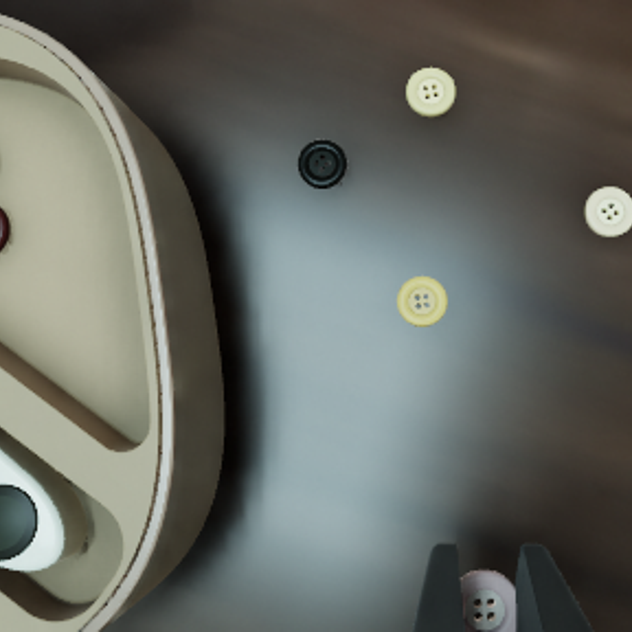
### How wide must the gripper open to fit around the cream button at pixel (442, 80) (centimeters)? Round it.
1

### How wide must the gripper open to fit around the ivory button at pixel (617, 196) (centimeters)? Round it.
1

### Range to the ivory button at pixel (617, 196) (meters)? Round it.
0.16

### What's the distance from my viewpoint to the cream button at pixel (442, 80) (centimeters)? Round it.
17

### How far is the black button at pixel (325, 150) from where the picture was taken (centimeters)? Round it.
16

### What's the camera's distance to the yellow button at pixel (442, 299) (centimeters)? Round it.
16

